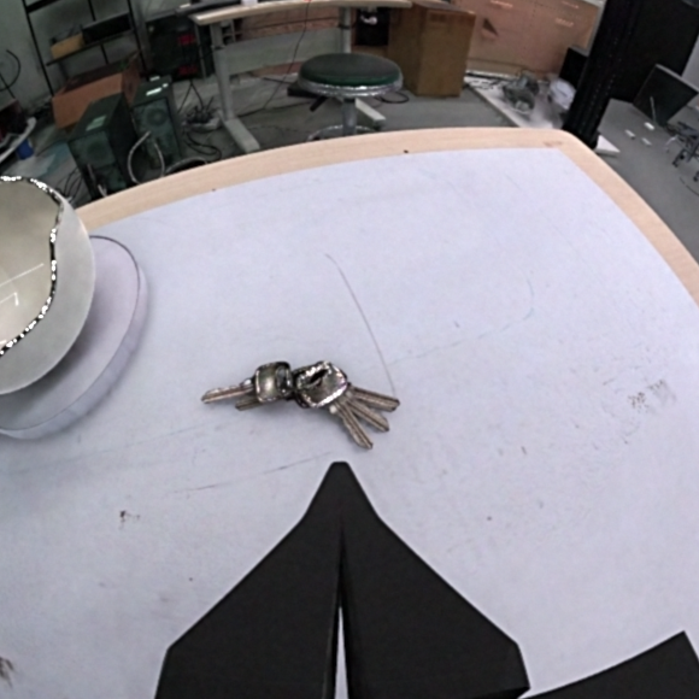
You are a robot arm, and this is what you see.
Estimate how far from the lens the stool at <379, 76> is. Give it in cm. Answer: 86.4 centimeters
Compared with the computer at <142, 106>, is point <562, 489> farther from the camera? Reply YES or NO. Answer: NO
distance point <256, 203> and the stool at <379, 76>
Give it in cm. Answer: 87.7 centimeters
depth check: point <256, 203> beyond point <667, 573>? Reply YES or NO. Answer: YES
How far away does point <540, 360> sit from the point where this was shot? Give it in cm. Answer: 22.2 centimeters
